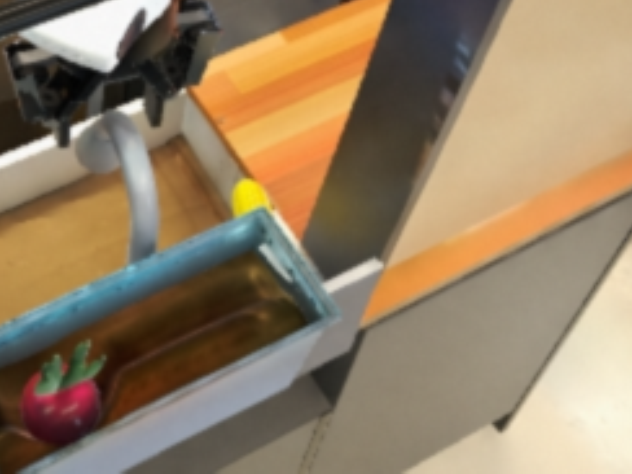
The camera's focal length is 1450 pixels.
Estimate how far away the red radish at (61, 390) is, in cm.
92.6
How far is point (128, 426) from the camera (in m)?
0.91
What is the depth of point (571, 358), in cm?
180.9
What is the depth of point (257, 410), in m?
1.28
